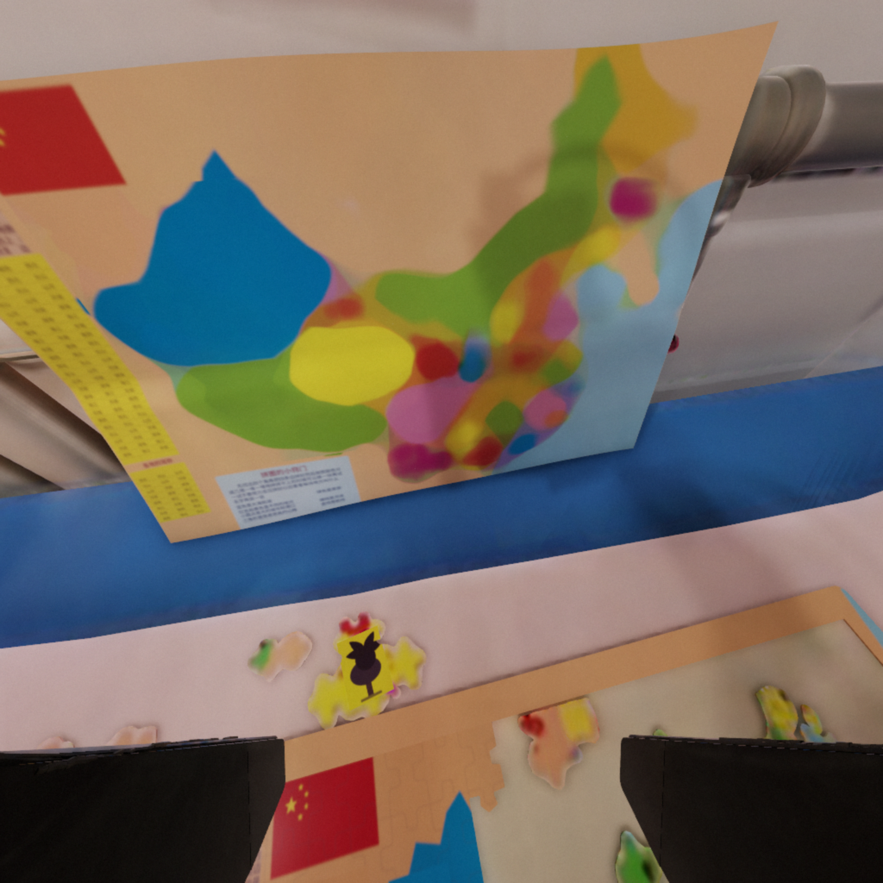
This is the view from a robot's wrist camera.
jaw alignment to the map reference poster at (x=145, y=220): Left: 146 millimetres and up: 170 millimetres.
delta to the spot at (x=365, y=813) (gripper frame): Left: 42 millimetres, down: 133 millimetres and forward: 96 millimetres.
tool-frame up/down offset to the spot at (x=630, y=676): Down: 85 millimetres.
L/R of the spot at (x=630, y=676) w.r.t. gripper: Right.
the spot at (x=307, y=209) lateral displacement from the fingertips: Left: 71 millimetres.
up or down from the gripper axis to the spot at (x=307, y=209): Up.
